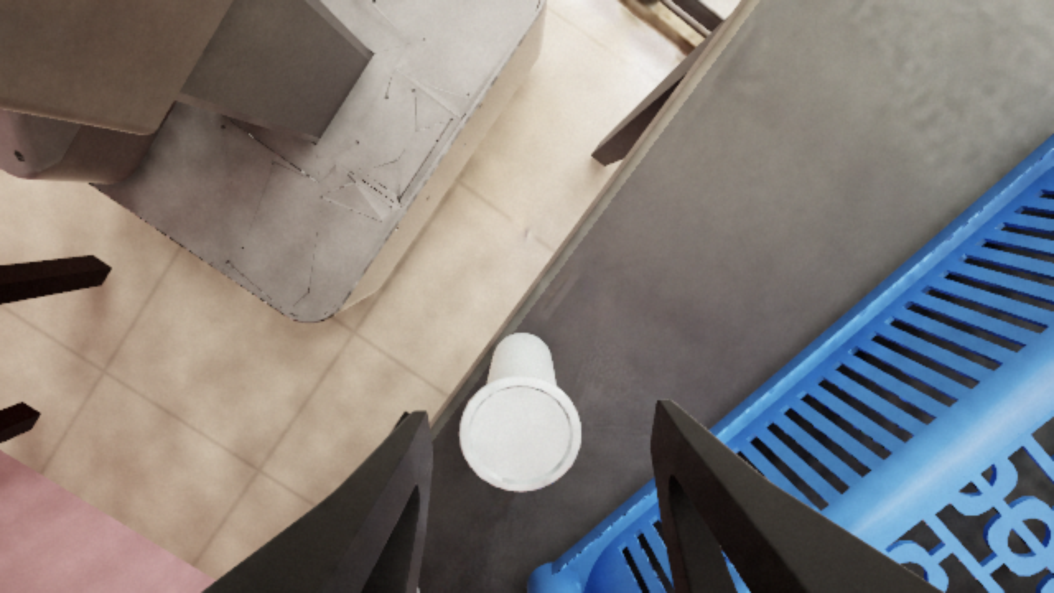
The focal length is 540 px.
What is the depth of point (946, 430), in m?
0.147
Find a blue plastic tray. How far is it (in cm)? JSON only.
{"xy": [876, 504], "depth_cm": 14.8}
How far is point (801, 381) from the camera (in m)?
0.199
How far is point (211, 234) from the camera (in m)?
0.624
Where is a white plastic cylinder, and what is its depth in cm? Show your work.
Pixel: (524, 448)
Edges: (477, 392), (579, 444)
Size in pixels = √((579 - 477)² + (444 - 392)²) = 114 px
True size ≈ 2.9 cm
Depth = focal length · true size / size in pixels = 540 · 2.9 / 114 = 13.7 cm
